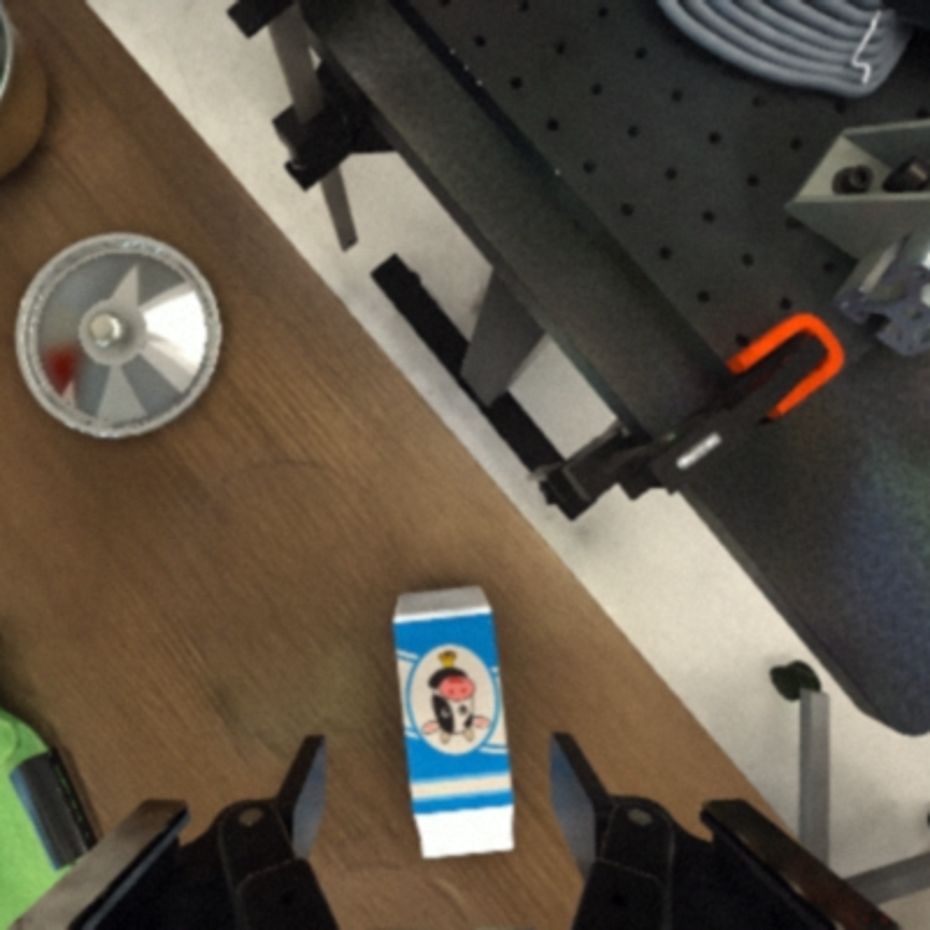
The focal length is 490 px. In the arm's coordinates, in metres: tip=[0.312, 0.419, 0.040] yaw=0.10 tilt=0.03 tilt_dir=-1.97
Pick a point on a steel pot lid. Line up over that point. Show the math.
Steel pot lid: at (119, 308)
Spot straight below the gripper: (435, 703)
Gap right in the picture ~ -0.147 m
Gap up in the picture ~ 0.166 m
Picture right, in the arm's axes = (cos(yaw), sin(yaw)) = (cos(0.10), sin(0.10)) = (0.995, 0.100)
Picture up, in the arm's axes = (-sin(yaw), cos(yaw)) = (-0.100, 0.995)
Move = gap right * picture right + gap up * picture up = -0.147 * (0.995, 0.100) + 0.166 * (-0.100, 0.995) = (-0.163, 0.150) m
New position = tip + move = (0.312, 0.419) + (-0.163, 0.150) = (0.149, 0.569) m
Distance to move = sqrt((-0.163)**2 + 0.150**2) = 0.222 m
Lined up already (within 0.02 m)? 0.222 >= 0.02, so no
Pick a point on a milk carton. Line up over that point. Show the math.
Milk carton: at (435, 738)
Spot straight below the gripper: (435, 703)
Gap right in the picture ~ 0.001 m
Gap up in the picture ~ -0.013 m
Picture right, in the arm's axes = (cos(yaw), sin(yaw)) = (cos(0.10), sin(0.10)) = (0.995, 0.100)
Picture up, in the arm's axes = (-sin(yaw), cos(yaw)) = (-0.100, 0.995)
Move = gap right * picture right + gap up * picture up = 0.001 * (0.995, 0.100) + (-0.013) * (-0.100, 0.995) = (0.002, -0.013) m
New position = tip + move = (0.312, 0.419) + (0.002, -0.013) = (0.314, 0.406) m
Distance to move = sqrt(0.002**2 + (-0.013)**2) = 0.013 m
Lined up already (within 0.02 m)? 0.013 < 0.02, so yes
